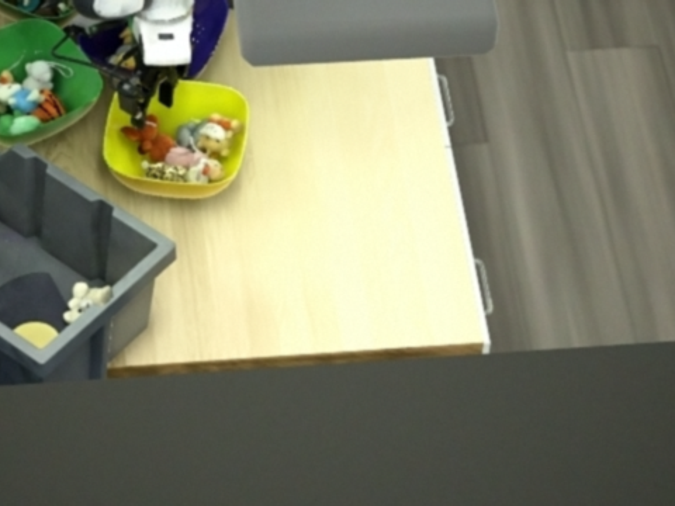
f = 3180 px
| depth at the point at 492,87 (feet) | 19.3 |
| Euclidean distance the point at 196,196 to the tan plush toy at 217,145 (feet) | 0.3 |
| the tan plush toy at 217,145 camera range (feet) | 14.8 |
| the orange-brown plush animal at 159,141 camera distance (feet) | 14.8 |
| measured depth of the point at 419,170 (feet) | 15.0 |
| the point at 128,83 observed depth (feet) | 14.0 |
